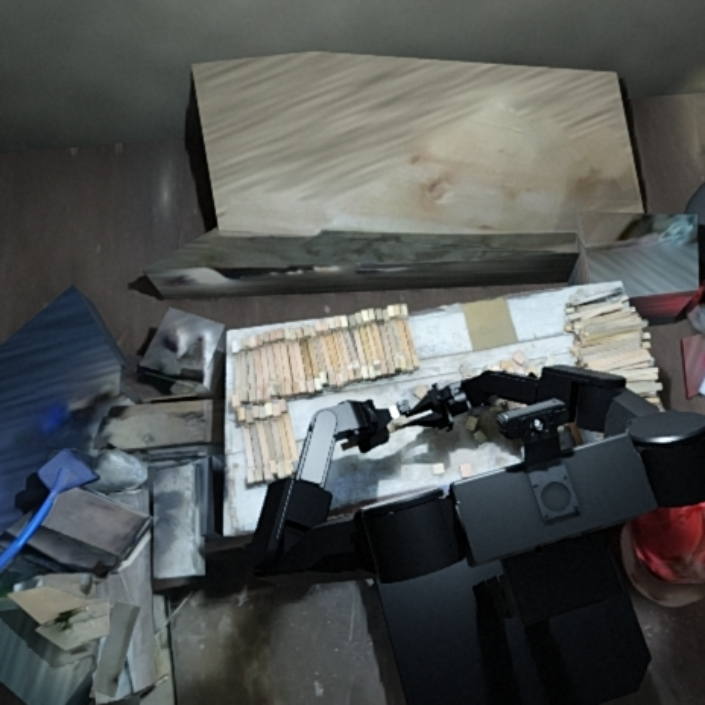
**Question:** Does the grey slab near 170,496 measure wider than 0.2 m across?
**Answer:** no

**Question:** Report the longest visible dimension of the grey slab near 170,496. Measure in m.
**Answer:** 0.29

**Question:** In the real world, how wide is the grey-brown block near 114,520 (m)?
**Answer:** 0.13

**Question:** What's the real length of the grey-brown block near 114,520, longest dimension (m)?
**Answer:** 0.22

